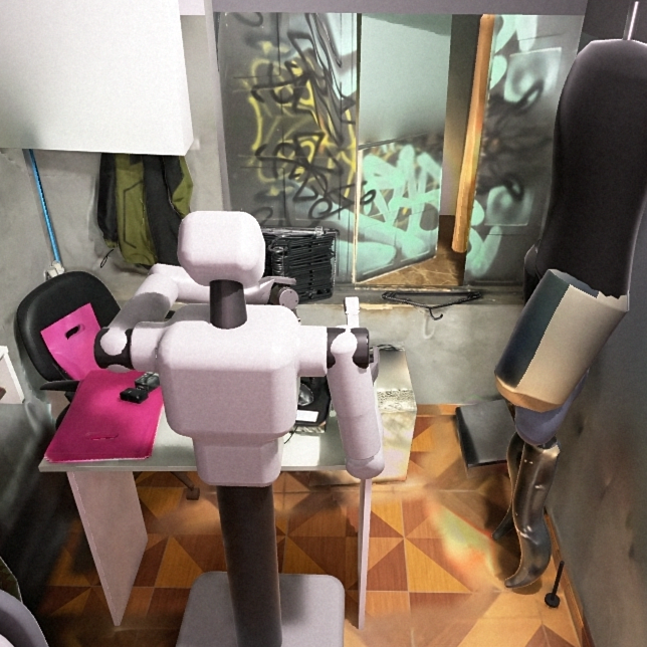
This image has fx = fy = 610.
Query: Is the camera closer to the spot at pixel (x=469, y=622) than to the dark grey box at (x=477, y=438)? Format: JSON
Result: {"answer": true}
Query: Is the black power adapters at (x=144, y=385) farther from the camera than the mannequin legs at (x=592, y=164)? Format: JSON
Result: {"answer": true}
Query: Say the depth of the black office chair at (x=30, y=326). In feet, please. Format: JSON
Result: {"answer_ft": 7.0}
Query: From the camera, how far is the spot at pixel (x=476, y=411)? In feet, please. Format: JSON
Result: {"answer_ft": 9.0}
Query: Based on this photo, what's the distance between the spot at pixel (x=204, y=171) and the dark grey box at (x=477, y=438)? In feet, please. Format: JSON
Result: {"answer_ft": 5.1}
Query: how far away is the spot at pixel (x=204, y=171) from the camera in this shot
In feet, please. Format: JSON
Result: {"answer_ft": 7.3}
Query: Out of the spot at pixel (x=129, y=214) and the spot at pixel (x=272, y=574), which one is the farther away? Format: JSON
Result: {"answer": "spot at pixel (x=129, y=214)"}
